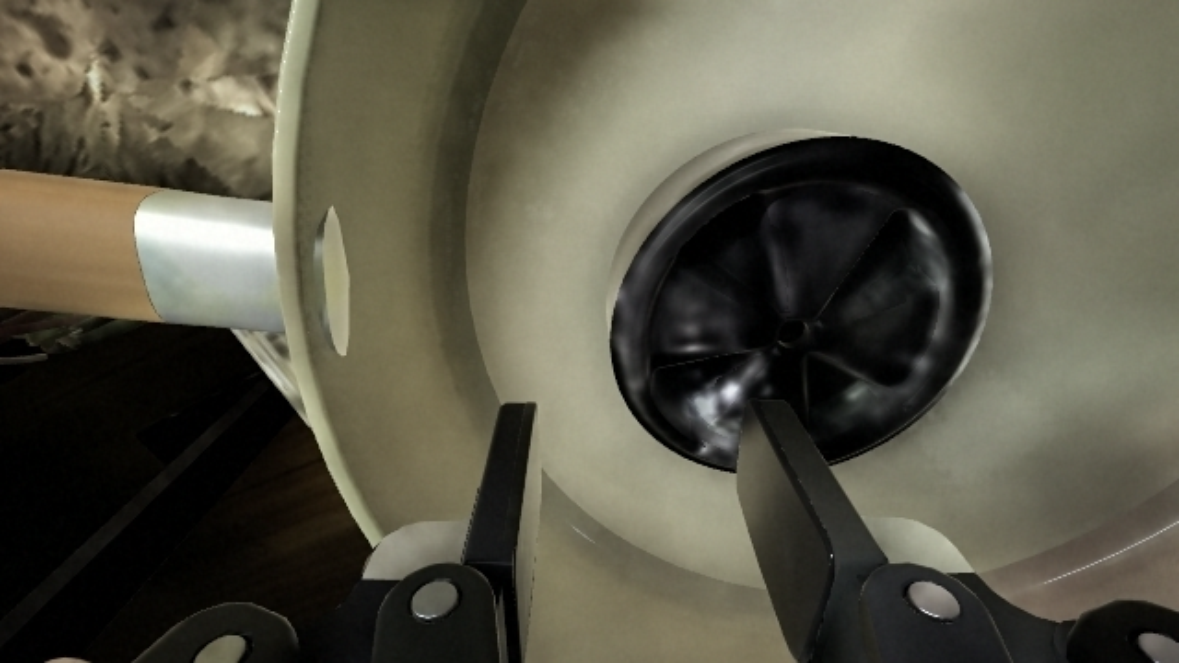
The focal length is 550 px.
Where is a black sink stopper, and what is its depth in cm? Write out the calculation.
Location: (899, 301)
Edge pixels: (606, 312), (992, 283)
Size in the image = √((992 − 606)² + (312 − 283)²) = 387 px
Physical size ≈ 8.5 cm
Depth = focal length × physical size / size in the image = 550 × 8.5 / 387 = 12.1 cm
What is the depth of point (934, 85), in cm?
12.7
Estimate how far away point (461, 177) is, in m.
0.136
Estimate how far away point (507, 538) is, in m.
0.068
